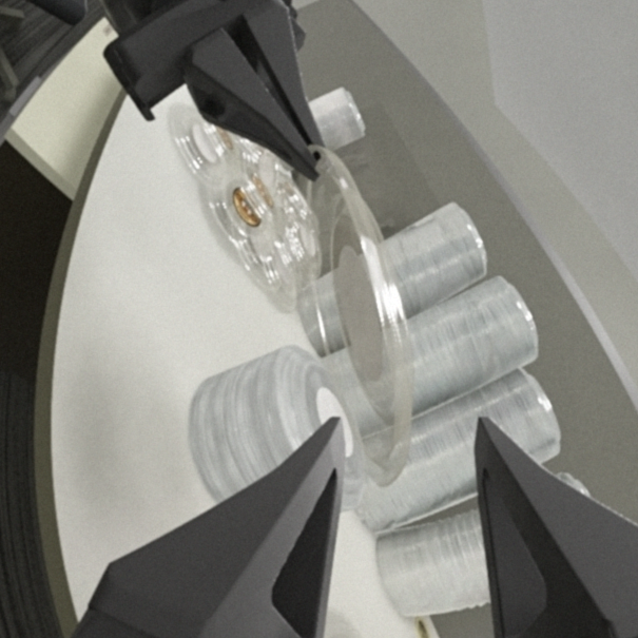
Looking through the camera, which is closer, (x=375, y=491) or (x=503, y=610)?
(x=503, y=610)

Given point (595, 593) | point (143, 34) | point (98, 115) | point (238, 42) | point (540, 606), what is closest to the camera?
point (595, 593)

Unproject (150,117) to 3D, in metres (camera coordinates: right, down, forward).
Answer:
(-0.096, -0.101, 0.175)

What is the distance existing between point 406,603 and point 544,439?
310 mm

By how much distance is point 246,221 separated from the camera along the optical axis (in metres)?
0.52

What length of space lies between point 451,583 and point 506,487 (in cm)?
50.3

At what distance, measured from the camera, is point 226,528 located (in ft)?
0.18

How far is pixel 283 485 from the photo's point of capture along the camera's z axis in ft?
0.23

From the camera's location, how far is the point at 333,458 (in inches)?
3.69

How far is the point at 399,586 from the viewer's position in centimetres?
45.0

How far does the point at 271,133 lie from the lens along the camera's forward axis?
151 millimetres

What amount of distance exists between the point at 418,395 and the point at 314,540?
0.49 metres

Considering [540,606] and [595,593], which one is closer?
[595,593]

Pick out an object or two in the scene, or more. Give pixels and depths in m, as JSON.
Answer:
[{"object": "office chair", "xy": [68, 4], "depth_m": 0.626}, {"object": "clear lid", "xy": [189, 143], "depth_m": 0.462}]

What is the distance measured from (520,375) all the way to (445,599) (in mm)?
348

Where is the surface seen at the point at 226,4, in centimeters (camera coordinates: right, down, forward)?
(-4.8, -12.7, 12.2)

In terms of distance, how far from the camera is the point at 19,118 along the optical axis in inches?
12.66

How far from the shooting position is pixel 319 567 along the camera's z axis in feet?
0.27
